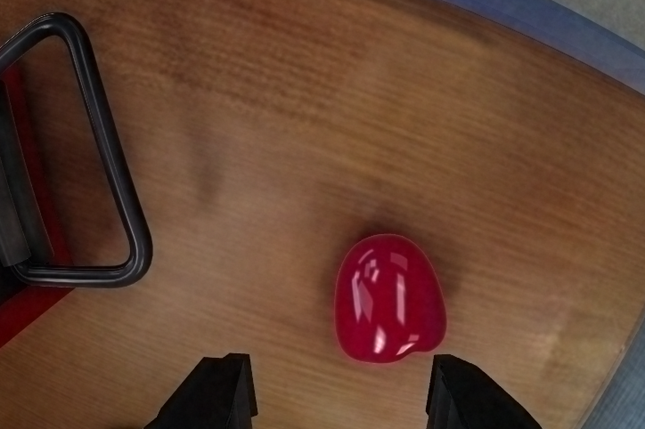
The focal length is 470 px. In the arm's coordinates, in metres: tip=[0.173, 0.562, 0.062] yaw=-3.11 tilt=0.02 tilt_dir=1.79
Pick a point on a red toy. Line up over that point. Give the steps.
Red toy: pixel (388, 303)
Spot straight below the gripper: (340, 304)
Gap right in the picture: about 0.016 m
Gap up in the picture: about 0.004 m
Picture right, in the arm's axes = (cos(yaw), sin(yaw)) = (cos(-3.11), sin(-3.11)) = (-1.000, -0.032)
Picture up, in the arm's axes = (-sin(yaw), cos(yaw)) = (0.032, -1.000)
Move = gap right * picture right + gap up * picture up = 0.016 * (-1.000, -0.032) + 0.004 * (0.032, -1.000) = (-0.016, -0.005) m
New position = tip + move = (0.173, 0.562) + (-0.016, -0.005) = (0.157, 0.557) m
Length of the move = sqrt((-0.016)^2 + (-0.005)^2) = 0.017 m
Lined up before the move (within 0.02 m)? 0.017 < 0.02, so yes
